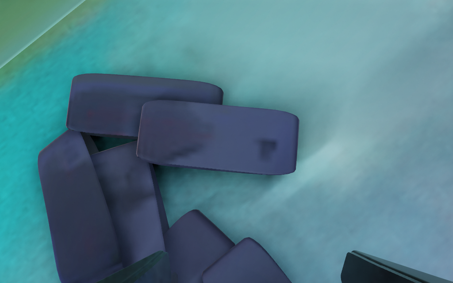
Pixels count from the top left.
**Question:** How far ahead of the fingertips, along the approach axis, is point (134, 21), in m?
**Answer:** approximately 0.121 metres

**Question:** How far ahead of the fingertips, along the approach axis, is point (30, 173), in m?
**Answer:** approximately 0.071 metres

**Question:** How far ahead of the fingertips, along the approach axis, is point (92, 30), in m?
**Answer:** approximately 0.120 metres

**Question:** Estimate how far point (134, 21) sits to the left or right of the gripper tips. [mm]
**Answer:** 55 millimetres to the left

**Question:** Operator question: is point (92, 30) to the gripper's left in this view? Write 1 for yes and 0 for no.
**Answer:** 1

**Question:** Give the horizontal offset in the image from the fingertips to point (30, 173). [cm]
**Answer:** 10.4 centimetres to the left

